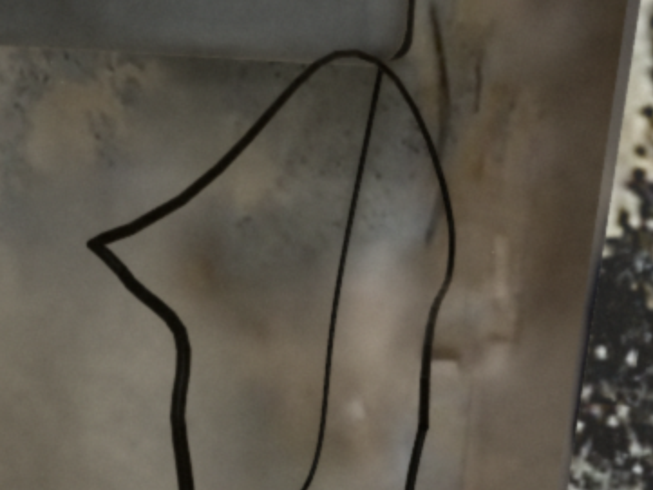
line length the point at (630, 179) to the black power cord near (179, 339): 27.8 cm
range to the point at (353, 102): 121.2 cm
the black power cord near (179, 339) camera range: 51.4 cm
